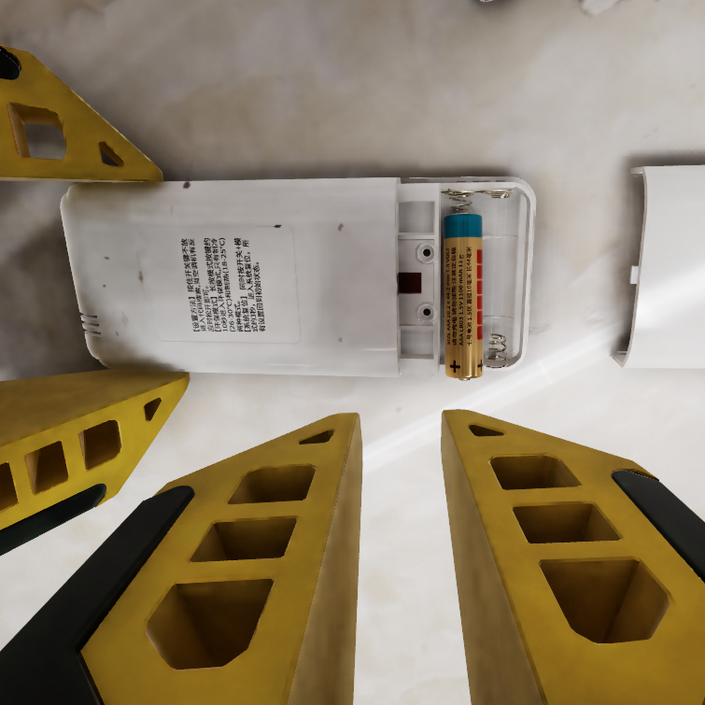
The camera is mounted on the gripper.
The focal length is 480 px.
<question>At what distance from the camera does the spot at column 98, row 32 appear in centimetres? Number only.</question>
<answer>13.3</answer>
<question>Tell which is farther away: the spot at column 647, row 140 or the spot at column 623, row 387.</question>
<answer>spot at column 623, row 387</answer>
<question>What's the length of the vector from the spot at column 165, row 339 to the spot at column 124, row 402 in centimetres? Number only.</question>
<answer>1.9</answer>
